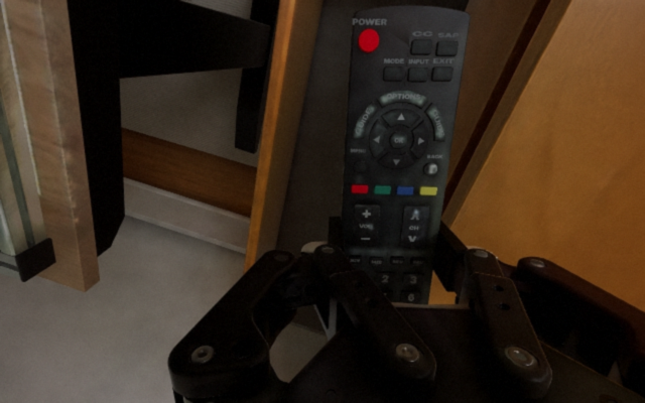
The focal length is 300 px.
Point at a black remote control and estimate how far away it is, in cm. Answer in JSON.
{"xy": [412, 47], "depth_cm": 12.1}
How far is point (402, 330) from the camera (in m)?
0.07
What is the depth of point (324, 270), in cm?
10.7
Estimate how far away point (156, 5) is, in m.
0.37
